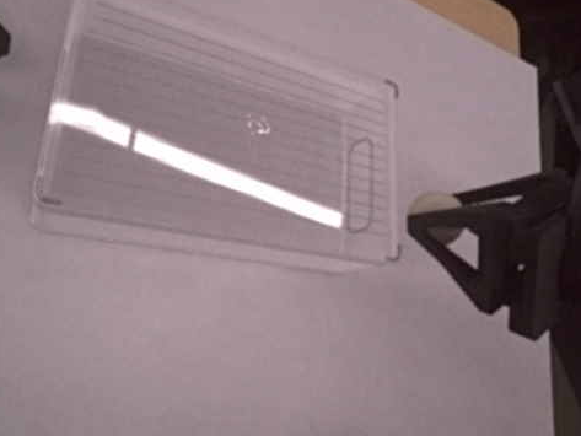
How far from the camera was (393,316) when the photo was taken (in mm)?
446

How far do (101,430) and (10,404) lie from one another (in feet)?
0.19

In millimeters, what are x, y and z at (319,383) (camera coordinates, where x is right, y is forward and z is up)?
(22, 392, -137)

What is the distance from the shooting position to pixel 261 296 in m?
0.38

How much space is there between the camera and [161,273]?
1.128 feet

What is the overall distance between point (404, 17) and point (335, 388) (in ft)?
1.34

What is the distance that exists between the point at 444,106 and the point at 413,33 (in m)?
0.09

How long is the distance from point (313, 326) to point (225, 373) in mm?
87

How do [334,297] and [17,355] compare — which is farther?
[334,297]

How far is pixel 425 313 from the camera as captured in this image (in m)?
0.47

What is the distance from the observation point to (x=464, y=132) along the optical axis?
21.78 inches

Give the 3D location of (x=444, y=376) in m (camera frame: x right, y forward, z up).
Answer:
(0.144, 0.461, -0.151)

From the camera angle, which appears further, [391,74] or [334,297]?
[391,74]

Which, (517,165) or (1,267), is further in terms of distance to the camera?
(517,165)

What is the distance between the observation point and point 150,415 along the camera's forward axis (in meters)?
0.32

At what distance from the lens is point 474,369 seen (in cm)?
48.3

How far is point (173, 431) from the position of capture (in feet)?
1.07
